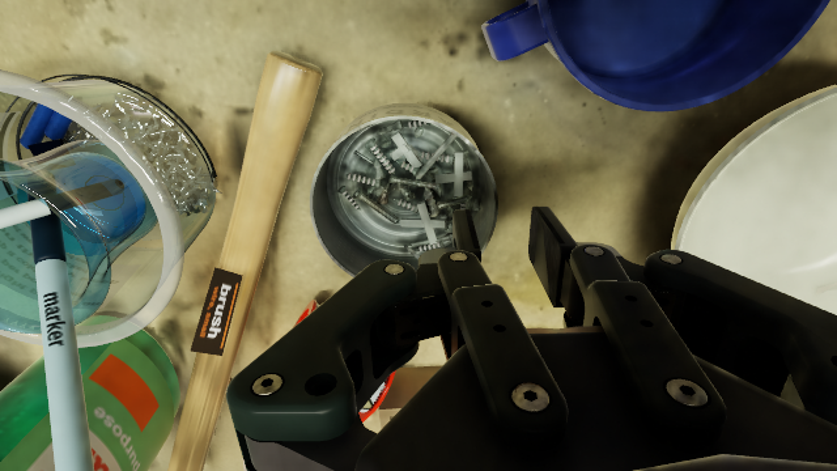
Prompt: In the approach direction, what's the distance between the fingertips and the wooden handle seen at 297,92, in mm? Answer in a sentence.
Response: The gripper's remaining advance to be level with the wooden handle seen at 297,92 is 43 millimetres.

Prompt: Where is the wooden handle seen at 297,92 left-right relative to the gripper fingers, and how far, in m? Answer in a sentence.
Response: Seen from the wrist camera, the wooden handle seen at 297,92 is offset from the fingertips by 0.083 metres left.

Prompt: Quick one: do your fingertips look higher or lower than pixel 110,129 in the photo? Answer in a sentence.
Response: In the photo, the fingertips appear lower than pixel 110,129.

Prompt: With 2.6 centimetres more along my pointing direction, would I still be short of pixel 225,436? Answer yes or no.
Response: Yes.

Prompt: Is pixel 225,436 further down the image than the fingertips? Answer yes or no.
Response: Yes.

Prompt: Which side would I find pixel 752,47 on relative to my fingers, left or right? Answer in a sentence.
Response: To reach pixel 752,47, the hand has to go right.

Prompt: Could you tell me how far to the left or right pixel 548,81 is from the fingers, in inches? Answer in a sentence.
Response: To be in line with pixel 548,81, the fingertips should slide 1.2 inches right.

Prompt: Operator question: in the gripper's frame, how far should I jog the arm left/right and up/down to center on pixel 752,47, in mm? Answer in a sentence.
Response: The sideways and vertical offset from the gripper's axis to pixel 752,47 is 97 millimetres right and 64 millimetres up.

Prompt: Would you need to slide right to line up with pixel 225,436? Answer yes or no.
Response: No.

